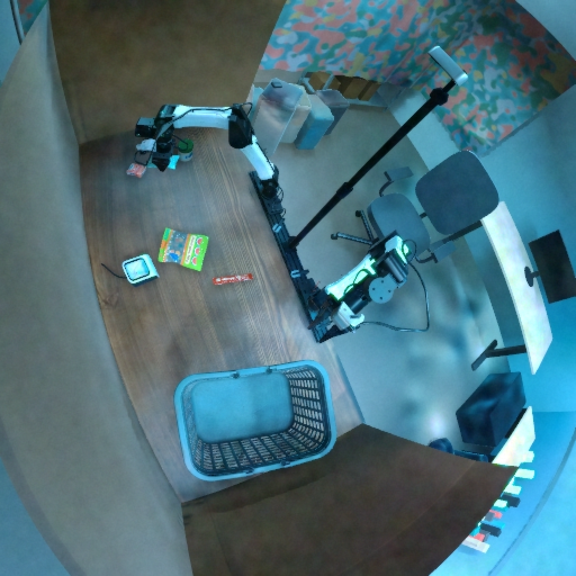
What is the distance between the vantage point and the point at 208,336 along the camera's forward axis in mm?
986

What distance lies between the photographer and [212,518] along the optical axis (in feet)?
2.198

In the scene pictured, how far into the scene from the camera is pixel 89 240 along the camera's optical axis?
0.908 meters

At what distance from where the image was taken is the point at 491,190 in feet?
4.585

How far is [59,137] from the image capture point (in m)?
0.632

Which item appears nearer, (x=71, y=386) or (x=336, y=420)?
(x=71, y=386)

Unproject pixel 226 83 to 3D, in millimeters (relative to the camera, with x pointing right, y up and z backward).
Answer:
(-279, 929, -1047)

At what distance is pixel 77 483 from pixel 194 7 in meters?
1.279

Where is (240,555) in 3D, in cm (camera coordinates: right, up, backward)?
(-12.0, -66.8, -48.4)

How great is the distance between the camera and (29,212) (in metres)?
0.387

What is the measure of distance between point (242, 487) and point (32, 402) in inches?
32.81

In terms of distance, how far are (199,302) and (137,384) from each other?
0.376m

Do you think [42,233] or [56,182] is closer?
[42,233]

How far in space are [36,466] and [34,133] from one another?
68.2 cm

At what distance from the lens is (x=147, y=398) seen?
0.856 meters

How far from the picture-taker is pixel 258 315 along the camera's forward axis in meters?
1.068

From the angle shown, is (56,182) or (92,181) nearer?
(56,182)
